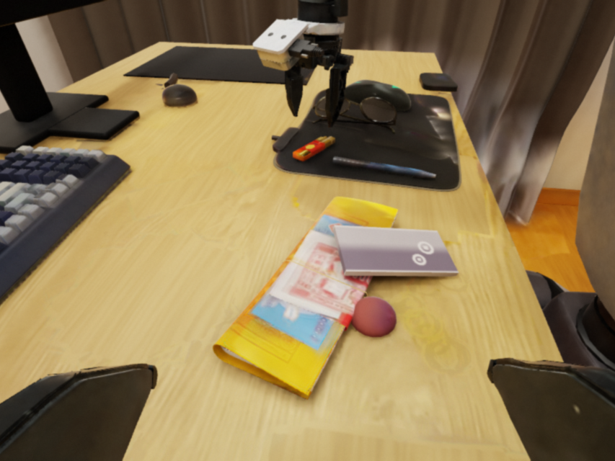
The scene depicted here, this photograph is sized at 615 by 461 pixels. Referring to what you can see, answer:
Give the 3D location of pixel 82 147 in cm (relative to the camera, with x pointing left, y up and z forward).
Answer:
(34.0, 12.6, 56.6)

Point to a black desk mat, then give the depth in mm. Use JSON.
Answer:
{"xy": [224, 62], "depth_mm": 917}

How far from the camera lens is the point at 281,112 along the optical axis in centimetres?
67.2

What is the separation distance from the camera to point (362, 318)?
0.977ft

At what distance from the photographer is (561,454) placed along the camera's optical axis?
6.4 cm

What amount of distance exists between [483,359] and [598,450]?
0.251m

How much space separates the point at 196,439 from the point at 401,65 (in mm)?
916

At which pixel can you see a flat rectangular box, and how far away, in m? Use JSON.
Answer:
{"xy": [367, 257], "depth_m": 0.334}

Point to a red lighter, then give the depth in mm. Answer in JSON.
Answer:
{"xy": [320, 142], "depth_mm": 539}

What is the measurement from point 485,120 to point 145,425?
4.722ft

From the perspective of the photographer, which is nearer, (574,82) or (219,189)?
(219,189)

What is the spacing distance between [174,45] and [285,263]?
3.232 feet

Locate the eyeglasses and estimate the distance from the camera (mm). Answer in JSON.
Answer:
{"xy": [372, 110], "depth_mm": 591}

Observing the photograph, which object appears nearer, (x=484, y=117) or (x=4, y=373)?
(x=4, y=373)

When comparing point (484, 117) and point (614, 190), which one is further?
point (484, 117)

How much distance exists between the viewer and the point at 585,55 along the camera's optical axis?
4.137 feet

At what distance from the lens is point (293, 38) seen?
0.389 meters

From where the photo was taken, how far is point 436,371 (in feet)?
0.896

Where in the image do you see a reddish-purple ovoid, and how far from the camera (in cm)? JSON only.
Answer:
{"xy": [376, 313], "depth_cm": 29.7}

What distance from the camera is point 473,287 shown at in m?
0.338

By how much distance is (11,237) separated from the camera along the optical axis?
362mm

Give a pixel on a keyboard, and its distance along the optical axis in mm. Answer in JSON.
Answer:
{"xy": [12, 234], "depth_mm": 364}

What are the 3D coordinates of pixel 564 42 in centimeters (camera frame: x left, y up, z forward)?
(-85.1, 62.1, 119.6)
